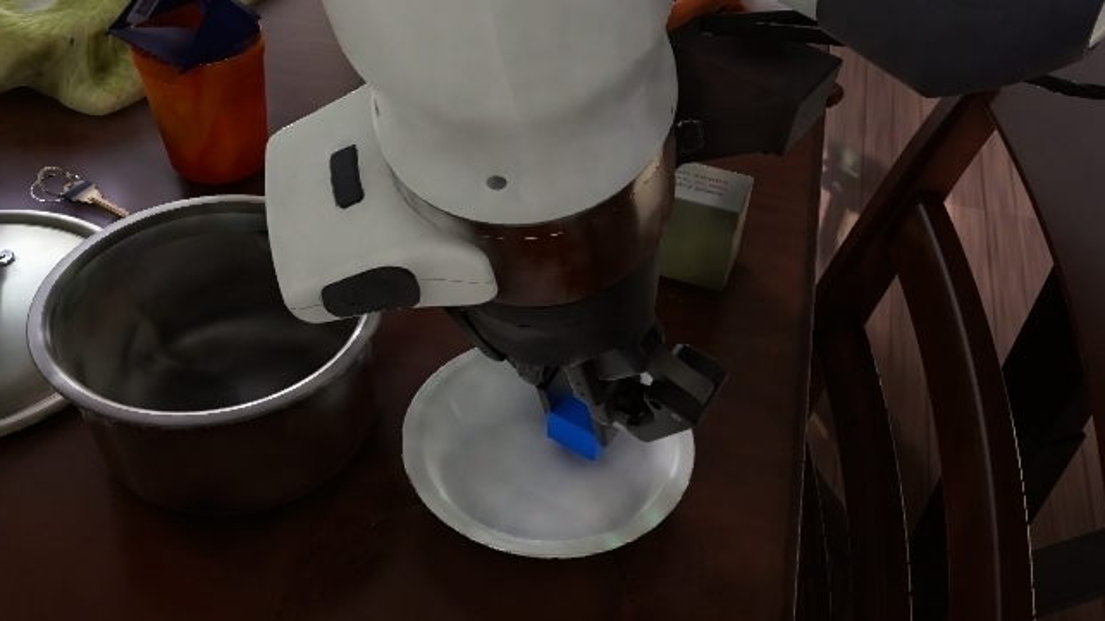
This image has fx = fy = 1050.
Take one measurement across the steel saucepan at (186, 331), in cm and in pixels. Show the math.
Real span ~ 16.1 cm
Edges: (90, 235), (331, 476)
Span in the image = sqrt((331 - 90)**2 + (476 - 235)**2) = 341 px
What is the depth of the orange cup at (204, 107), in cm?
61.3
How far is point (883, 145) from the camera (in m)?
2.07
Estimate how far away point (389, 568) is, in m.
0.48
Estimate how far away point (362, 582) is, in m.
0.47
